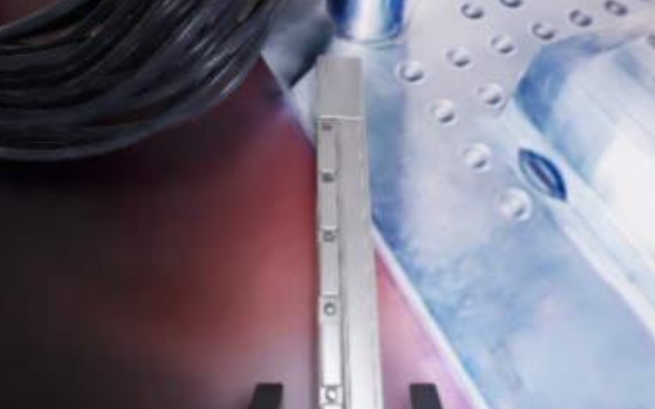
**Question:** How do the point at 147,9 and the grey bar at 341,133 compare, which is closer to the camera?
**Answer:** the point at 147,9

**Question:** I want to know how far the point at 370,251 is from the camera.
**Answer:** 19.5 centimetres

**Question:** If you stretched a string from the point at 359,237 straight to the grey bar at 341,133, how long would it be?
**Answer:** 4.3 centimetres

